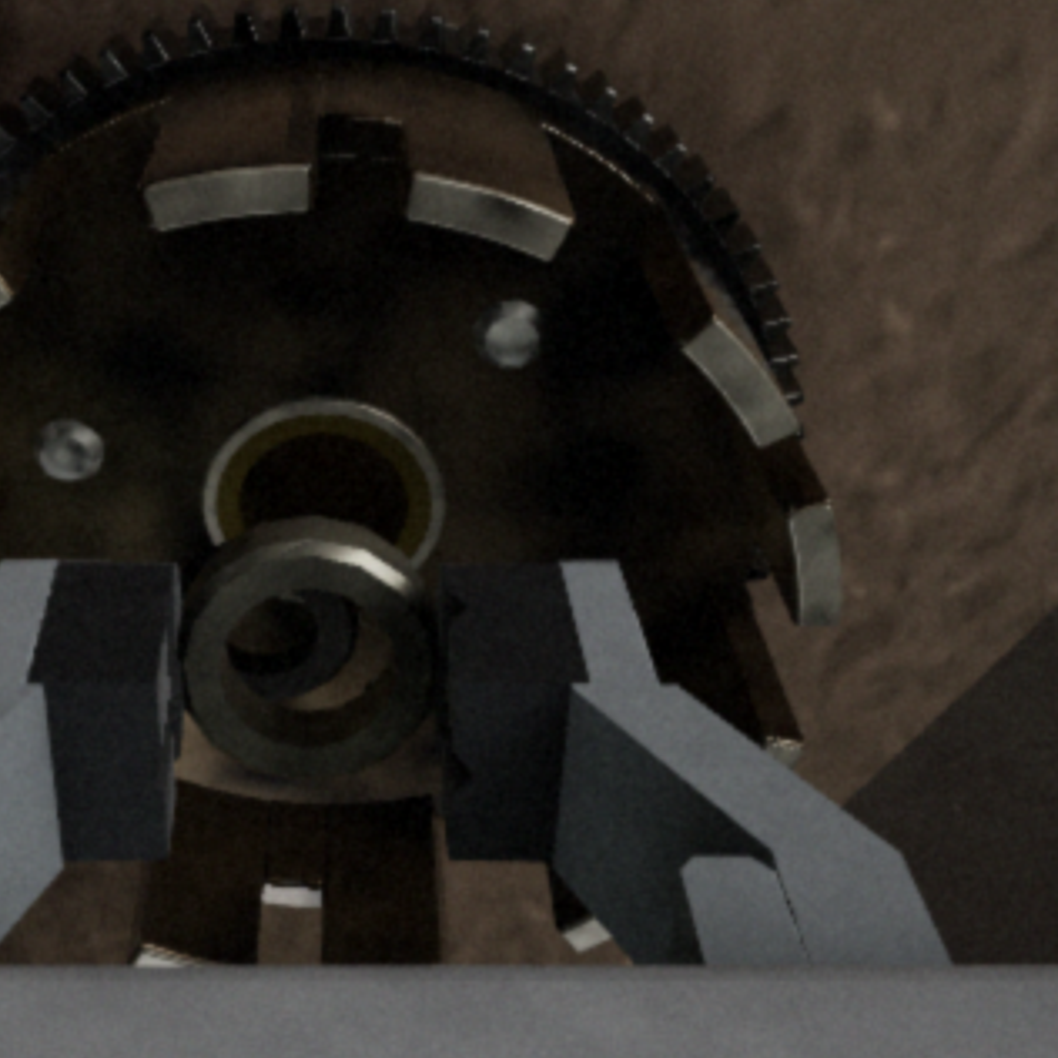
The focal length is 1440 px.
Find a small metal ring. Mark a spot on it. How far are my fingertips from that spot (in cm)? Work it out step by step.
Where the fingertips would meet: pixel (308, 616), depth ~ 12.4 cm
Small metal ring: pixel (333, 731), depth ~ 12.5 cm
Ahead = object depth - fingertip depth = 12.5 - 12.4 = 0.1 cm
Right of the fingertips ~ 0.2 cm
Down from the fingertips ~ 1.0 cm
Distance = sqrt(ahead**2 + right**2 + down**2) = sqrt(0.1**2 + 0.2**2 + 1.0**2) = 1.0 cm
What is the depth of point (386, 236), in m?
0.158
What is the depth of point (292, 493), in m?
0.192
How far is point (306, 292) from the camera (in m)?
0.161
